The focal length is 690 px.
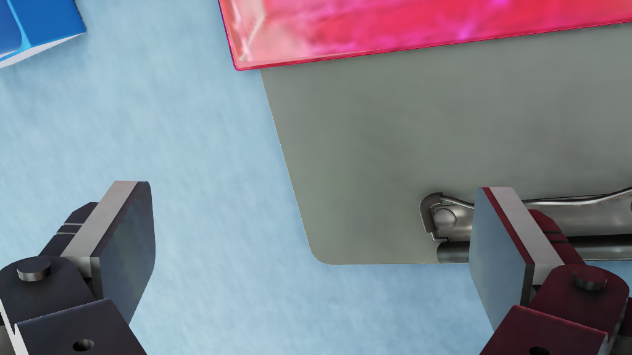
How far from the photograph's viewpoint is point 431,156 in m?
0.288

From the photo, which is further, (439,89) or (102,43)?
(102,43)

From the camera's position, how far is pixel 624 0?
0.759 ft

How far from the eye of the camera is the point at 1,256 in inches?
17.75

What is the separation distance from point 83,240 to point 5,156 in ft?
1.063

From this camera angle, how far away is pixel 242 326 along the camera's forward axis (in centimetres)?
38.0

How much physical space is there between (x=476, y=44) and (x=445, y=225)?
7.8cm

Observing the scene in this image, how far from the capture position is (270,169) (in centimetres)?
33.1

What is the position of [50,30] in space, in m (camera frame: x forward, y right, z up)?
(0.327, -0.126, 0.070)

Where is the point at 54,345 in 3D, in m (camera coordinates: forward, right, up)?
(0.084, -0.032, -0.020)

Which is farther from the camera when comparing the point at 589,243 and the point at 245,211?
the point at 245,211

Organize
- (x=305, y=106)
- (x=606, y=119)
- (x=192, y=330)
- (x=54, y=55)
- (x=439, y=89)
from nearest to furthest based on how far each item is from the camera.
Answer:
(x=606, y=119) < (x=439, y=89) < (x=305, y=106) < (x=54, y=55) < (x=192, y=330)

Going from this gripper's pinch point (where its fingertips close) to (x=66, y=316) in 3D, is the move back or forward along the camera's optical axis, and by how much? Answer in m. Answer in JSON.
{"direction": "back", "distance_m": 0.067}

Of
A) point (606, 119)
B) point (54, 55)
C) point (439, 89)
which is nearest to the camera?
point (606, 119)

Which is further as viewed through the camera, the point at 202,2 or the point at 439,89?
the point at 202,2

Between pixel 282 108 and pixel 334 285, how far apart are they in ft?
0.305

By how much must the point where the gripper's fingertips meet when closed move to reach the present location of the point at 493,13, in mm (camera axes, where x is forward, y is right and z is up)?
(95, 65, 70)

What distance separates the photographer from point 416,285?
320mm

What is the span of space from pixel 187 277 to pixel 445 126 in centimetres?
17.9

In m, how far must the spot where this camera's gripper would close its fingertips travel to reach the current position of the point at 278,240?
0.192

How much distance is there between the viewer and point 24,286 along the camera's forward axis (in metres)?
0.105

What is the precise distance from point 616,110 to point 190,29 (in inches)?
7.35

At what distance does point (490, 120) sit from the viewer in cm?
27.1

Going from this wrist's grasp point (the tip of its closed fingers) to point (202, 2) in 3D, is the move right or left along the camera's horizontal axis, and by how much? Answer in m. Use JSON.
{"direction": "left", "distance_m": 0.051}

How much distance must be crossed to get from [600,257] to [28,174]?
31.6cm

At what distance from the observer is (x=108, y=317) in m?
0.089

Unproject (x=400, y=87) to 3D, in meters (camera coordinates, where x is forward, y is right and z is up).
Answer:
(0.282, 0.034, 0.037)
